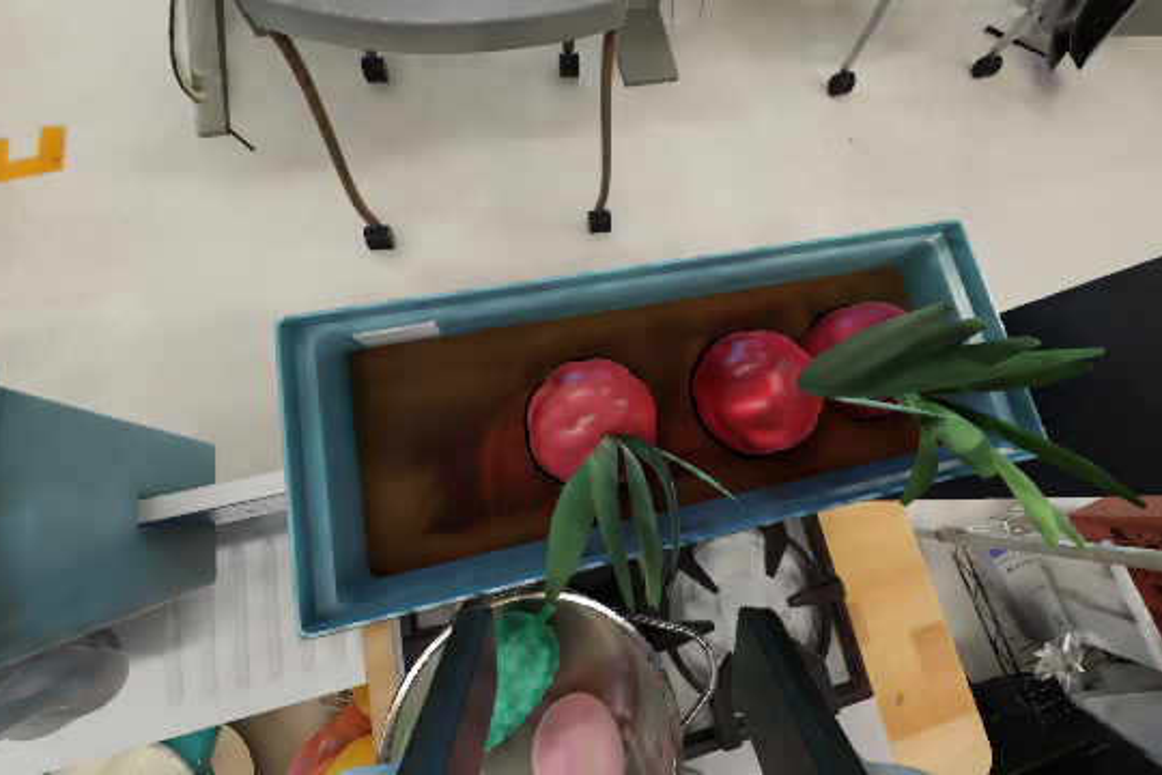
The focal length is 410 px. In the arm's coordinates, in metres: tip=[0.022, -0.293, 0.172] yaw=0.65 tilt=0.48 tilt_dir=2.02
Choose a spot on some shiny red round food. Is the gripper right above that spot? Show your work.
Shiny red round food: at (603, 425)
Going straight down, the gripper lands at: (572, 533)
Offset right in the image ~ 0.002 m
Offset up in the image ~ 0.052 m
Image right, in the arm's axes = (cos(yaw), sin(yaw)) = (cos(0.65), sin(0.65)) = (0.796, 0.605)
Image up, in the arm's axes = (-sin(yaw), cos(yaw)) = (-0.605, 0.796)
Move = offset right * image right + offset up * image up = 0.002 * (0.796, 0.605) + 0.052 * (-0.605, 0.796) = (-0.030, 0.043) m
Target = tip + move = (0.022, -0.293) + (-0.030, 0.043) = (-0.008, -0.250) m
Distance to move = sqrt((-0.030)**2 + 0.043**2) = 0.052 m
Lined up (within 0.02 m)? 0.052 >= 0.02, so no
